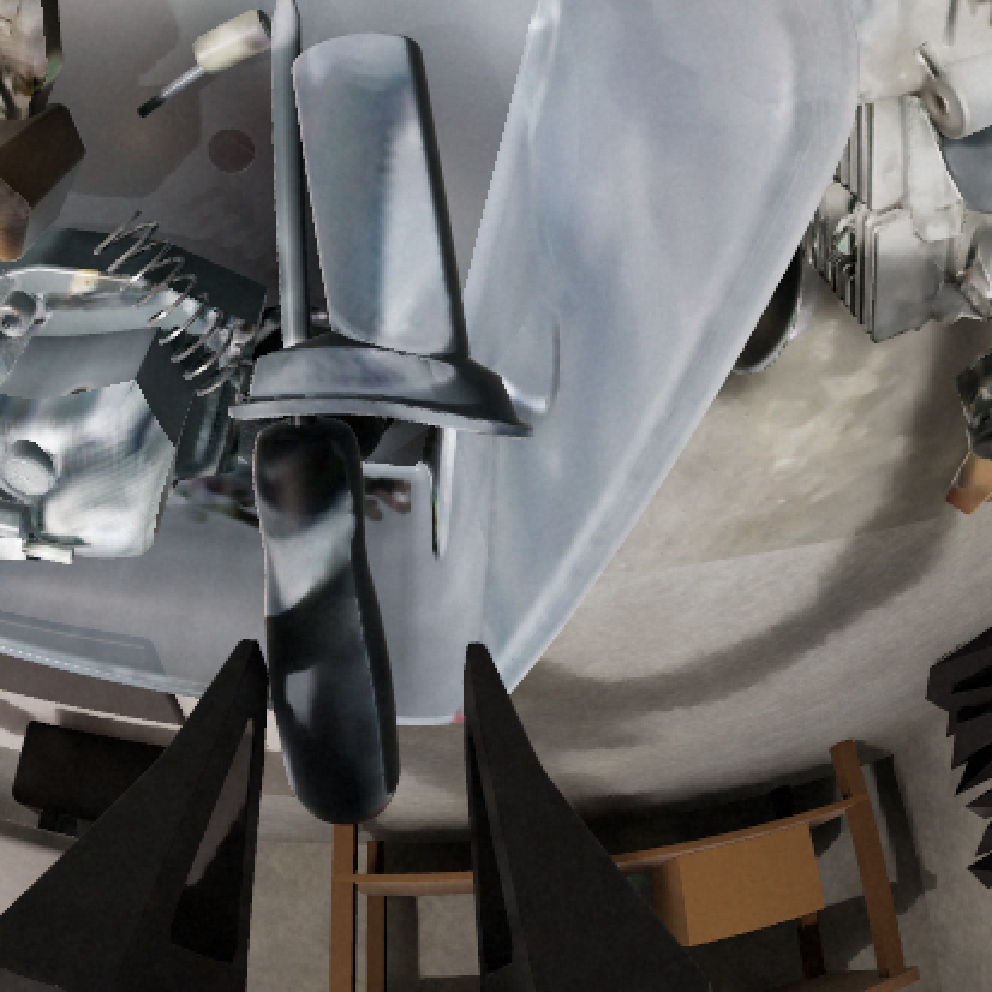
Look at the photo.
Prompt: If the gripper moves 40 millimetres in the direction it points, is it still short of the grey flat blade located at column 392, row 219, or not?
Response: no

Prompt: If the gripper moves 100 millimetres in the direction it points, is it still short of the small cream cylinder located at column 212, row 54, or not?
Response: no

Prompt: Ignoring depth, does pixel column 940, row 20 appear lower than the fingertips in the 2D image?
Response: no

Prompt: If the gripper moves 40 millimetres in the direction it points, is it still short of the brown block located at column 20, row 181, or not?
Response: no

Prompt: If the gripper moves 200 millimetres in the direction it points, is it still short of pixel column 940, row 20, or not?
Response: no

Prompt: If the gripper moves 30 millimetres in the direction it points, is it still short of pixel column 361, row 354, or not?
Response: no

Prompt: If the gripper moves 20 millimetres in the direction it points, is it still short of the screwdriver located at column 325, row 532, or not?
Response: no

